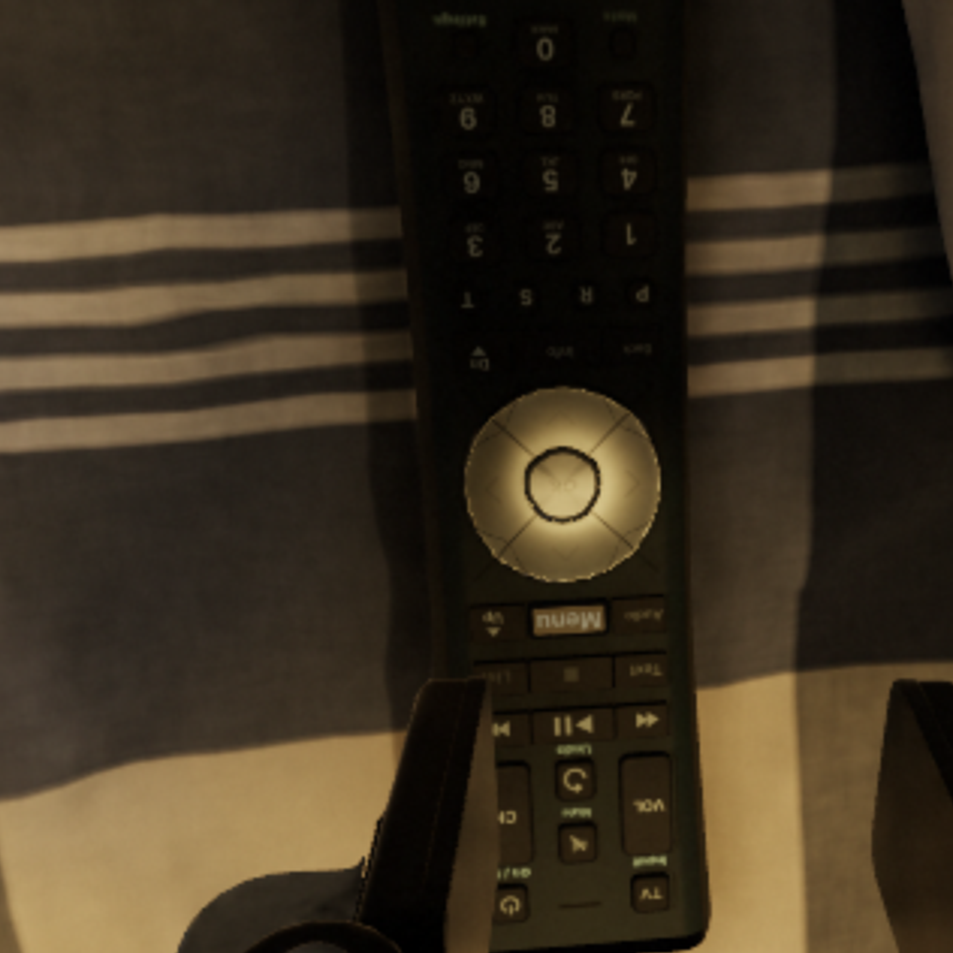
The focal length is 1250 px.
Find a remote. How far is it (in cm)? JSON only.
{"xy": [514, 363], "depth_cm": 20.6}
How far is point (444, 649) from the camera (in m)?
0.223
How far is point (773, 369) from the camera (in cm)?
22.7
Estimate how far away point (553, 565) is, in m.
0.215
